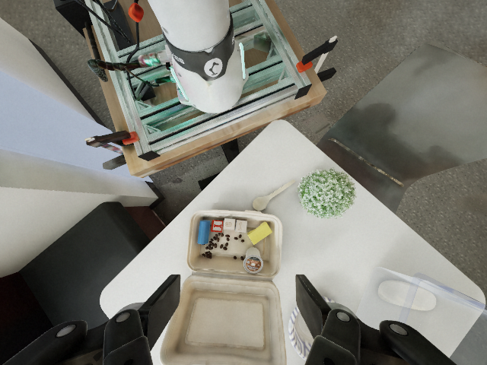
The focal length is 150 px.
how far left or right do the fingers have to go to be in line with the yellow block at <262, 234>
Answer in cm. To line the gripper up with the yellow block at <262, 234>, it needs to move 5.3 cm to the right.
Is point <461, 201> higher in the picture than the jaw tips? Yes.
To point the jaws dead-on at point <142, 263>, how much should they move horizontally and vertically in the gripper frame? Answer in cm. To line the gripper up with point <142, 263> in its own frame, it should move 28.2 cm to the left and 12.1 cm down.
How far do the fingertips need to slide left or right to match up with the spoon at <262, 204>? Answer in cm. The lateral move that lines the hand up with the spoon at <262, 204> is 5.9 cm to the right.
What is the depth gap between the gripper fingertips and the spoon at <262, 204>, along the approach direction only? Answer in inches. In the pointing direction, the distance still to close between the jaws and the spoon at <262, 204> is 12.0 in.
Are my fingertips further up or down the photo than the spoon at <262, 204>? In the photo, the fingertips appear further down.
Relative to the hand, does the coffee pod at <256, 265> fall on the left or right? Aligning the TCP with the coffee pod at <256, 265> requires a shift to the right.
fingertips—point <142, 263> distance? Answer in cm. The gap between the jaw tips and point <142, 263> is about 43.6 cm.
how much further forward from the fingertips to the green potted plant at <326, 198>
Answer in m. Measured along the approach axis, the fingertips are short of the green potted plant at <326, 198> by 0.186 m.
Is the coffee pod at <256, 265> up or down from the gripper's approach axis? In the gripper's frame, the vertical direction toward the coffee pod at <256, 265> is down.
